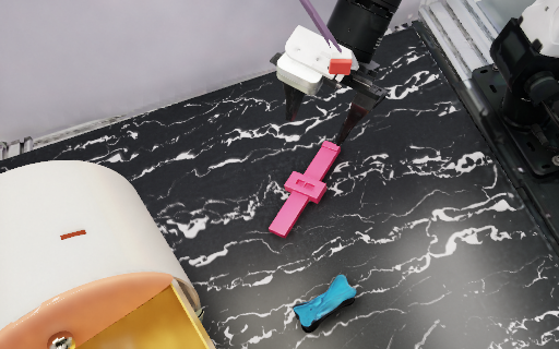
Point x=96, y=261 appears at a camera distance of 521 millimetres.
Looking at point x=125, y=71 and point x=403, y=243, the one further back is point x=125, y=71.
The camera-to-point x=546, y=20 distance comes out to 654 millimetres.
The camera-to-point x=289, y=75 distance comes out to 513 millimetres.
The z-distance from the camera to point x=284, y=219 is 779 millimetres.
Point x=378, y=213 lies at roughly 771 millimetres from the camera.
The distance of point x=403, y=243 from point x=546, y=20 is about 308 millimetres.
